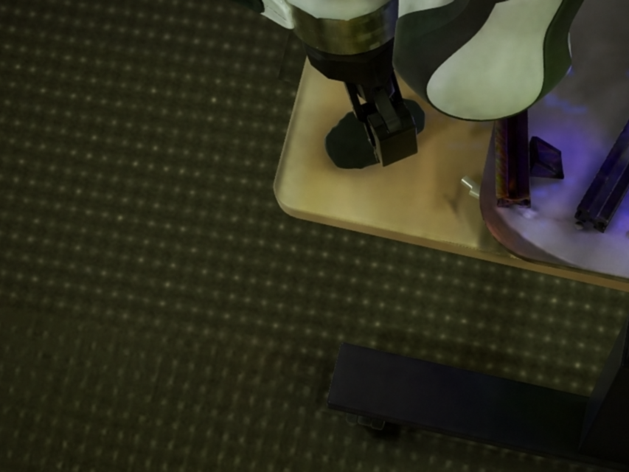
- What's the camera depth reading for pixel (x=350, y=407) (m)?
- 1.97 m
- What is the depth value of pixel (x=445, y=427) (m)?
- 1.95 m
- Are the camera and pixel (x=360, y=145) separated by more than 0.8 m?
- yes
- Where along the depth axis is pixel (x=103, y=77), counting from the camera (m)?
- 2.21 m
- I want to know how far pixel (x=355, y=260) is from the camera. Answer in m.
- 2.11 m
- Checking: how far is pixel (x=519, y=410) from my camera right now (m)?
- 1.96 m
